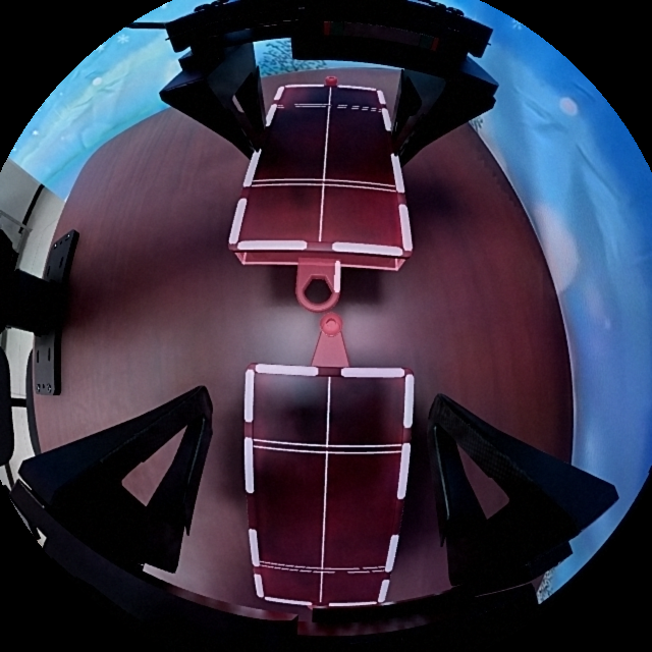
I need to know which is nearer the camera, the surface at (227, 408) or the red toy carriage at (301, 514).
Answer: The red toy carriage at (301, 514).
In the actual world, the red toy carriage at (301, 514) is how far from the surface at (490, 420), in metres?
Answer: 0.138m.
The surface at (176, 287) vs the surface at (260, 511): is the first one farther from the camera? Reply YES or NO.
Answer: YES.
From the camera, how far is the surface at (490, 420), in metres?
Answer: 0.140m.
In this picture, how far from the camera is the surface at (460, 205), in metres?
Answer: 0.172m.
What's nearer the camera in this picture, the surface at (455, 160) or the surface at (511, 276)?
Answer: The surface at (511, 276).
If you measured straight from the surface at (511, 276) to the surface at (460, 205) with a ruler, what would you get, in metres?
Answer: 0.073m.
